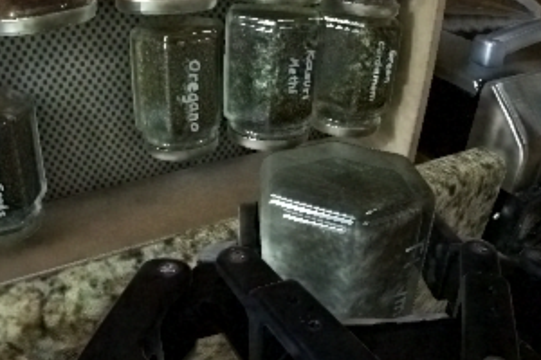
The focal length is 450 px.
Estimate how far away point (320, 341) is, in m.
0.083
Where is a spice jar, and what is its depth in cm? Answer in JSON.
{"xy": [166, 99], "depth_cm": 27.2}
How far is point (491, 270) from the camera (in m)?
0.112
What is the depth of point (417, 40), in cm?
33.8
